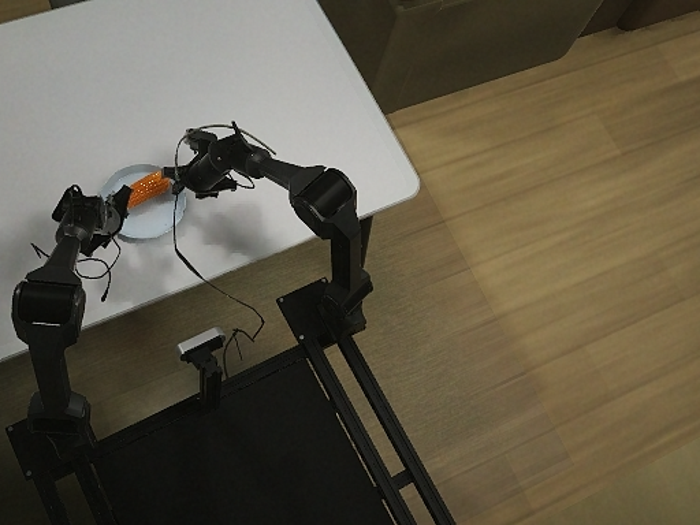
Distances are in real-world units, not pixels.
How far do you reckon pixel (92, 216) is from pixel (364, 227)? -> approx. 0.86 meters
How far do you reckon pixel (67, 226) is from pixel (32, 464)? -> approx. 0.50 meters
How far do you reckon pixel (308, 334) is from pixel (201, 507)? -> approx. 0.41 meters
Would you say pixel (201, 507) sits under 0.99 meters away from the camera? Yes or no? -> no
